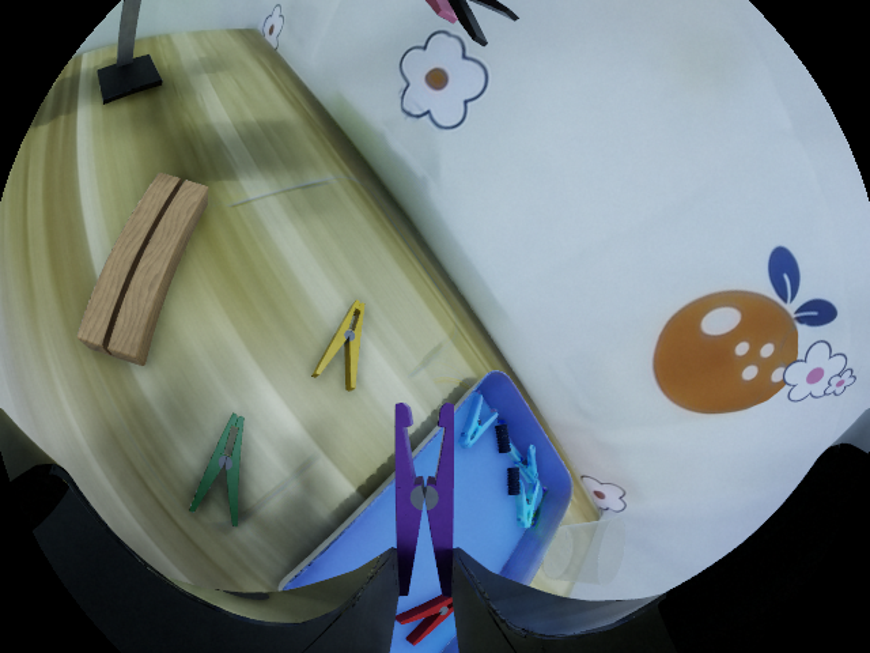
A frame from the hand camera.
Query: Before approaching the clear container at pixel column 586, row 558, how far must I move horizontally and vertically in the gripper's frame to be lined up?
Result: 164 mm right and 197 mm down
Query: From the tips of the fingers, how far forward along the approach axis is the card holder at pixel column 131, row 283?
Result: 59 mm
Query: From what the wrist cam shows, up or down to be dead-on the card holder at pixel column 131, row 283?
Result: up
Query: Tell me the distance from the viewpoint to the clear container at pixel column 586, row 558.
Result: 238 mm
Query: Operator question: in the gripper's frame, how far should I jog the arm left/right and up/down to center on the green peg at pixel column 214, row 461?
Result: 128 mm left and 17 mm down
